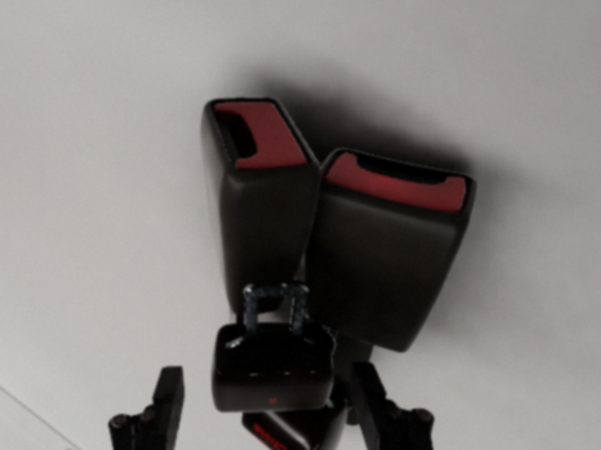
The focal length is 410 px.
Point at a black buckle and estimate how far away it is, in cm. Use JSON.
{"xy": [279, 356], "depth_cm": 16.4}
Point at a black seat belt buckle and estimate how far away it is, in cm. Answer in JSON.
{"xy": [240, 163], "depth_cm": 11.9}
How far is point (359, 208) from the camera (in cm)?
13.0
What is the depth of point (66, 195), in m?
0.252
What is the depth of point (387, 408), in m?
0.145
